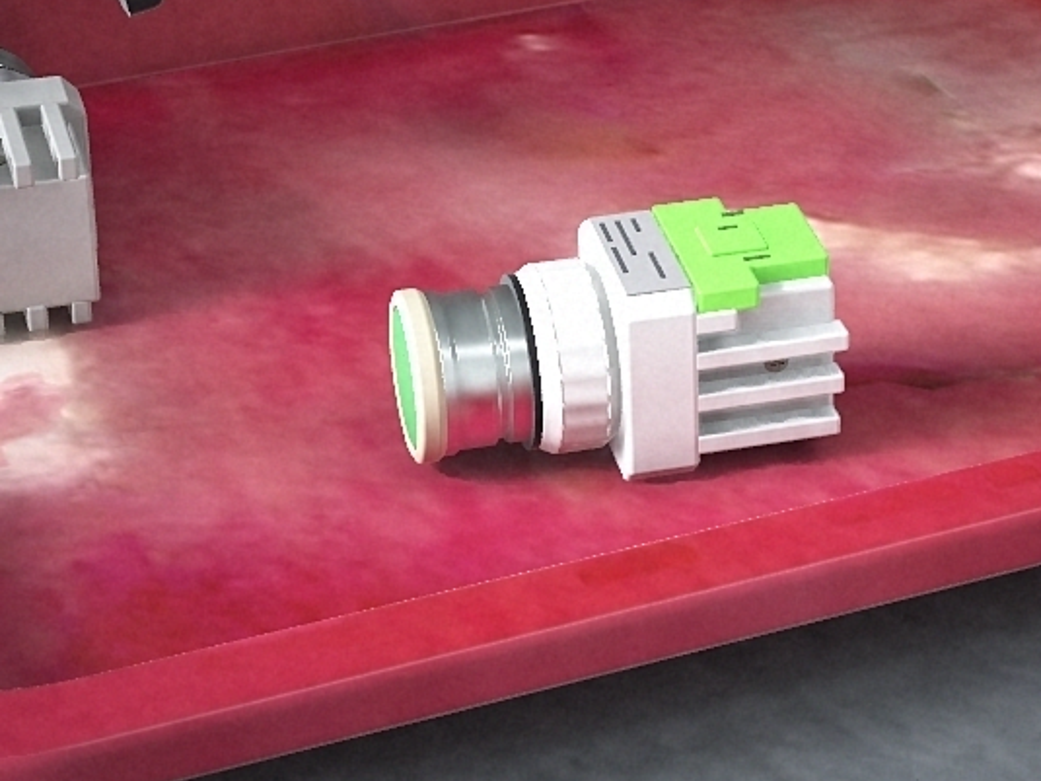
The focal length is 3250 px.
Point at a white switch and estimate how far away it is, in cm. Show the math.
Position in the image: (732, 293)
Endpoints: (395, 389), (834, 309)
Size in pixels = sqrt((834 - 395)^2 + (389 - 309)^2) = 446 px
Actual size: about 6.5 cm
Distance from the camera = focal length * actual size / size in pixels = 3250 * 6.5 / 446 = 47.4 cm
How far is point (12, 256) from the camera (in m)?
0.51
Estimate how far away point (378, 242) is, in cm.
54.6
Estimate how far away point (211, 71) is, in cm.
60.7
